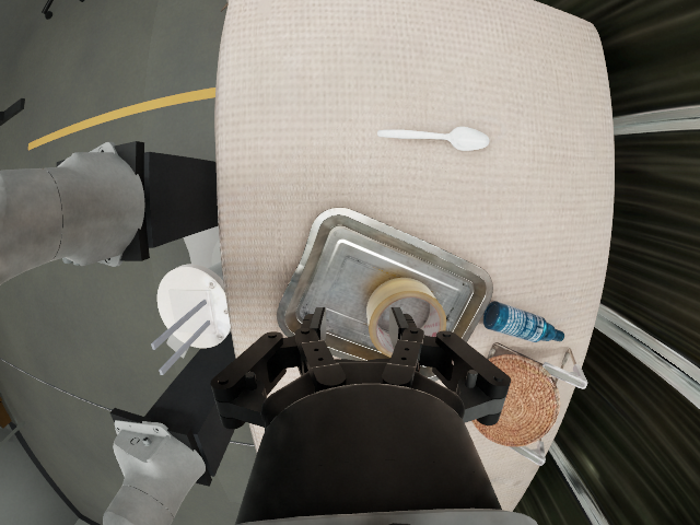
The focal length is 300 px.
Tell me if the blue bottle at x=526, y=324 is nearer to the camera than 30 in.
Yes
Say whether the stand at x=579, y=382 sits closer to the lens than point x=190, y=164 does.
Yes
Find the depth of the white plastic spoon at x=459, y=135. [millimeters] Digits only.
341
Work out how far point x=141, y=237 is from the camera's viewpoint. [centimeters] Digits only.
36.2
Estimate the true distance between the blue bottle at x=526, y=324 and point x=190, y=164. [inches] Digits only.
23.6
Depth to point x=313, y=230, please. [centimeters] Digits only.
35.7
